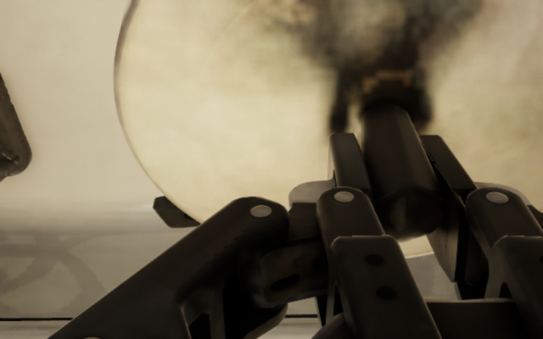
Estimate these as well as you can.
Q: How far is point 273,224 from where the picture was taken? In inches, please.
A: 4.6 in
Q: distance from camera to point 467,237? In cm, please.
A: 12.9 cm
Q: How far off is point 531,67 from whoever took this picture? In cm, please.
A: 15.1 cm
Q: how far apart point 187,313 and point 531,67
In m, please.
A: 0.110 m
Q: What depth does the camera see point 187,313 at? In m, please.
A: 0.098 m
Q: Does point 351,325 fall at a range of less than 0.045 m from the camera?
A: No
